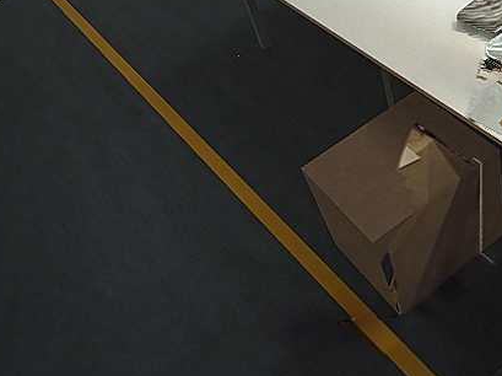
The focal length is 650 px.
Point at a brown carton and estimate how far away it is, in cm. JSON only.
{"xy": [420, 164], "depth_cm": 242.7}
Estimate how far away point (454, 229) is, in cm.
251.9
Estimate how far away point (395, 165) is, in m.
2.449
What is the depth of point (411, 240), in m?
2.377
